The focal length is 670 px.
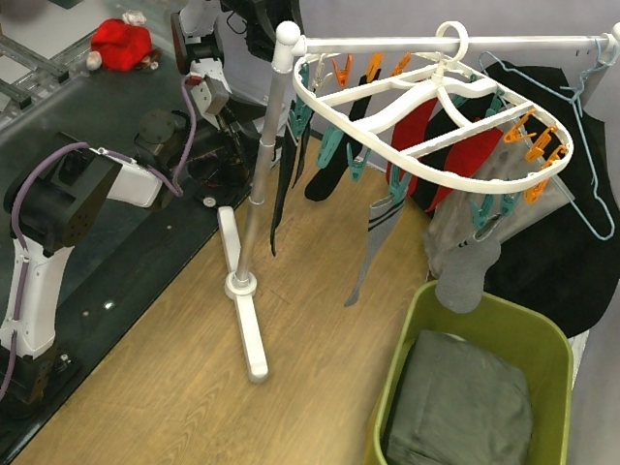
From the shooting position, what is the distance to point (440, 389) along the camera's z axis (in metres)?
1.10

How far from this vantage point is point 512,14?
1204mm

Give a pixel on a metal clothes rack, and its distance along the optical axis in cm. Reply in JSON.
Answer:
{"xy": [288, 47], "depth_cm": 83.0}

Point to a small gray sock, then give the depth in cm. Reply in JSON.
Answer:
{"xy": [467, 273], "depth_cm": 102.9}

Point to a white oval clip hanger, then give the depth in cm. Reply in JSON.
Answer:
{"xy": [463, 92], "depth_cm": 100.7}

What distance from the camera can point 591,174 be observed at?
1.05 metres

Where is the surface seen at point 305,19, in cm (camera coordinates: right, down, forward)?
(-0.9, -45.8, 143.7)

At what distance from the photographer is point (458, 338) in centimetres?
117.1

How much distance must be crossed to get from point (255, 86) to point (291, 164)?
619mm

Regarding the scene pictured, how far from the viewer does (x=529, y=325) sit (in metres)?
1.15

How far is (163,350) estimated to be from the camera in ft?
3.77

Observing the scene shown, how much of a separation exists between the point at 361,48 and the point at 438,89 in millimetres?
148

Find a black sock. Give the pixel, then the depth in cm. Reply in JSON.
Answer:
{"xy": [286, 177], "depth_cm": 110.4}

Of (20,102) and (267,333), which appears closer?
(267,333)

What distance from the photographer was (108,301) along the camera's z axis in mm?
1186

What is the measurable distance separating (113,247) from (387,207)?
0.61 m

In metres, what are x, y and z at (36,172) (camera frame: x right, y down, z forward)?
(-0.314, -0.068, 0.766)

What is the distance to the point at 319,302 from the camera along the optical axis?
127.2 centimetres

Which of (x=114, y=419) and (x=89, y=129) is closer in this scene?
(x=114, y=419)

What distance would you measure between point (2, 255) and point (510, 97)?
0.92 metres
